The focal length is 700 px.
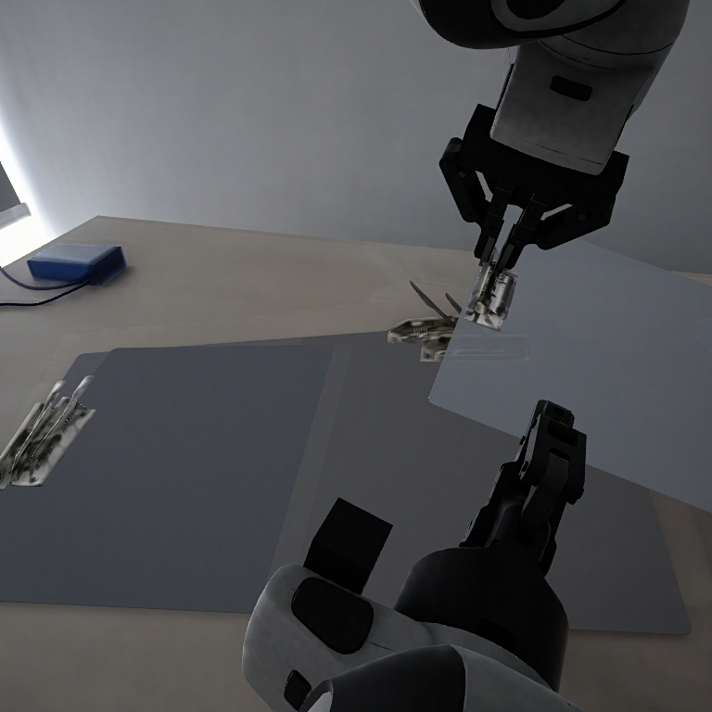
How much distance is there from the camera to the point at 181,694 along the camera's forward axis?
1.300ft

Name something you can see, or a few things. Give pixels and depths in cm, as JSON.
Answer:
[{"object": "blue box", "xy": [81, 261], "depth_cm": 86.5}, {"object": "grey folder", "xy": [424, 331], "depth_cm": 68.7}]

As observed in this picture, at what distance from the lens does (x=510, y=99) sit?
368 millimetres

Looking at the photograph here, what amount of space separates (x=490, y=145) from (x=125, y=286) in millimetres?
592

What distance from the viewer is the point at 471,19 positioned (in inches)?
11.98

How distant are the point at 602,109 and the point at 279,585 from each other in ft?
0.934

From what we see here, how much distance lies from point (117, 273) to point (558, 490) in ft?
2.386

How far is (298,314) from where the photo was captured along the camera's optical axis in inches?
29.85

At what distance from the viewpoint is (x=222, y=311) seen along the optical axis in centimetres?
78.1

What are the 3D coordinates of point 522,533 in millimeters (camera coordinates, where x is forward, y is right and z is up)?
(310, 74, -78)

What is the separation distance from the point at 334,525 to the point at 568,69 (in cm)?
26.8

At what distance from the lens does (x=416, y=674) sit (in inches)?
5.99

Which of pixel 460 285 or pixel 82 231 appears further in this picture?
pixel 82 231

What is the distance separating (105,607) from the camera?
1.486 feet

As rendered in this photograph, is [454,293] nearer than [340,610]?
No

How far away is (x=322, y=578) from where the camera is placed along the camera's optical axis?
0.273 m

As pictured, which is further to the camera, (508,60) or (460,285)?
(460,285)

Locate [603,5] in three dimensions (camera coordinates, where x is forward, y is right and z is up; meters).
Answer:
(0.315, 0.111, 0.157)
